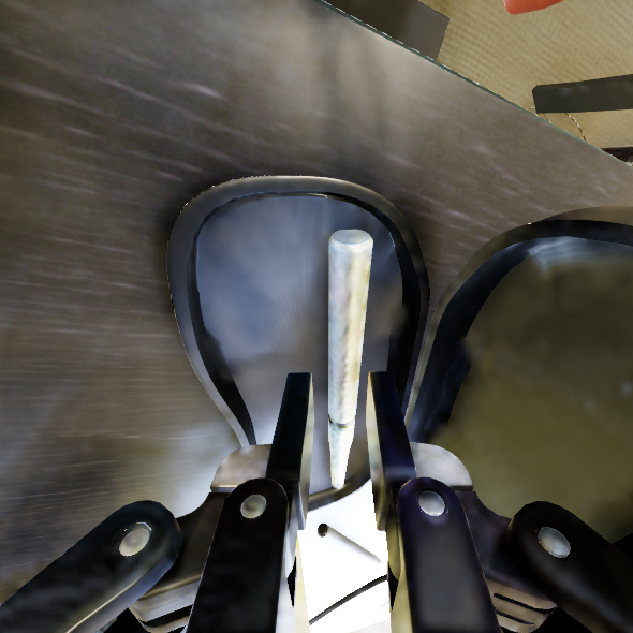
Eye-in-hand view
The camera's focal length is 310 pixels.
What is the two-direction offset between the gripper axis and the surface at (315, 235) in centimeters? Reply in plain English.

Depth aside, aligning with the surface at (315, 235) needs a move of 0.7 cm left and 4.9 cm up.

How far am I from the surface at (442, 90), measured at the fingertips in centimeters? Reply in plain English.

Distance from the fingertips to the surface at (442, 90): 8.7 cm.

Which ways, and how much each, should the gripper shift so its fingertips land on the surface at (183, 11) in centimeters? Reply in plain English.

In the tool frame, the surface at (183, 11) is offset from the fingertips by 3.0 cm left, 8.9 cm up and 0.5 cm forward.

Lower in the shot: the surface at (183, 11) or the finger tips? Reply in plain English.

In the shot, the finger tips appear lower than the surface at (183, 11).

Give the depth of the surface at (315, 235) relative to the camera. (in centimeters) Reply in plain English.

The z-distance from the camera to the surface at (315, 235) is 7.9 cm.

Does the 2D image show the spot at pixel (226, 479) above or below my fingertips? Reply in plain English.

In the 2D image, the spot at pixel (226, 479) is below the fingertips.

